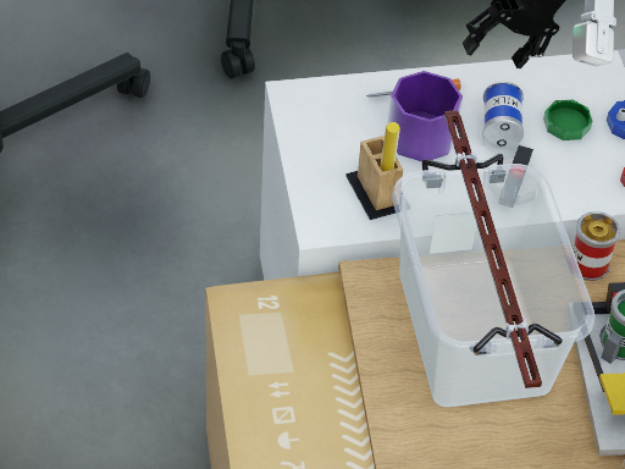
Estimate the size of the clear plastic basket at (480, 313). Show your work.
Real size ≈ 35.5 cm
Edge pixels: (447, 111), (524, 397)
Size in pixels = √((524 - 447)² + (397 - 111)²) = 296 px
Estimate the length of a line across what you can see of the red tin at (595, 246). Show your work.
Real size ≈ 5.0 cm
Edge pixels: (573, 241), (613, 251)
Size in pixels = √((613 - 573)² + (251 - 241)²) = 41 px
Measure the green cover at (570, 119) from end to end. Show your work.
Real size ≈ 6.4 cm
Edge pixels: (543, 119), (592, 119)
Size in pixels = 592 - 543 = 49 px
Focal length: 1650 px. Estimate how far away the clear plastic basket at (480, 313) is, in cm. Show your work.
Distance = focal length × real size / size in pixels = 1650 × 35.5 / 296 = 197.9 cm
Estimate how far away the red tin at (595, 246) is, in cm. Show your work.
Distance = focal length × real size / size in pixels = 1650 × 5.0 / 41 = 201.2 cm
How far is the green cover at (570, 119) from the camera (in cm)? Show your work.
Distance = focal length × real size / size in pixels = 1650 × 6.4 / 49 = 215.5 cm
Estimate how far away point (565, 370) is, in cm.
196.5
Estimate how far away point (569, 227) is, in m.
2.10
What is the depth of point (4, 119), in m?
2.52
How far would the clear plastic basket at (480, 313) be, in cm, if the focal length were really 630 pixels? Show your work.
Distance = focal length × real size / size in pixels = 630 × 35.5 / 296 = 75.6 cm
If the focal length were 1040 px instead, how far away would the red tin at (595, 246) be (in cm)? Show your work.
Distance = focal length × real size / size in pixels = 1040 × 5.0 / 41 = 126.8 cm
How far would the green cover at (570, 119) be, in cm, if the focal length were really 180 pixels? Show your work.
Distance = focal length × real size / size in pixels = 180 × 6.4 / 49 = 23.5 cm
